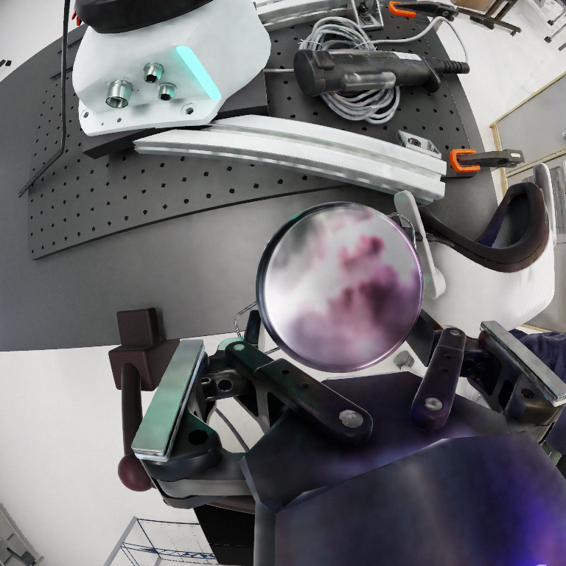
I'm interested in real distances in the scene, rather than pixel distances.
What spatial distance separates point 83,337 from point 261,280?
318mm

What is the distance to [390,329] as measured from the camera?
0.131 metres

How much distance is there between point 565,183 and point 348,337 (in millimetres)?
1071

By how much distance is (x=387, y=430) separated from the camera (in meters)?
0.069

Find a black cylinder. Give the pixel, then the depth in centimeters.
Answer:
(326, 68), 20.9 centimeters

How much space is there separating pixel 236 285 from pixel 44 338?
313mm

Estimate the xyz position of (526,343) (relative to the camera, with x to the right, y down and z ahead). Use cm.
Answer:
(55.7, 13.9, 47.1)

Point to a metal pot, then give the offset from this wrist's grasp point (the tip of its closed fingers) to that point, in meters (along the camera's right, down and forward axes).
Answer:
(354,267), offset (0.003, -0.025, -0.040)

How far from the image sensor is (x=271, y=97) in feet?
0.900

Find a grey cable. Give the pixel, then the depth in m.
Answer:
(359,114), 0.256 m

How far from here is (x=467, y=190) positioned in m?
0.285

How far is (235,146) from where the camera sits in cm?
23.9

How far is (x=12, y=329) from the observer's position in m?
0.312

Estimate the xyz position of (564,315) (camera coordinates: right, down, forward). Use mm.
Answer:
(933, 106, 609)

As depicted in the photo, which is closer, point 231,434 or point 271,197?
point 271,197

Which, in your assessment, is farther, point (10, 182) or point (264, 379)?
point (10, 182)

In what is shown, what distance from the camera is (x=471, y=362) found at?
0.106 metres

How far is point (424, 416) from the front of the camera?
0.066 meters

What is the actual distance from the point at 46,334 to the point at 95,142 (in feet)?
0.918

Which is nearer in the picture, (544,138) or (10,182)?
(10,182)
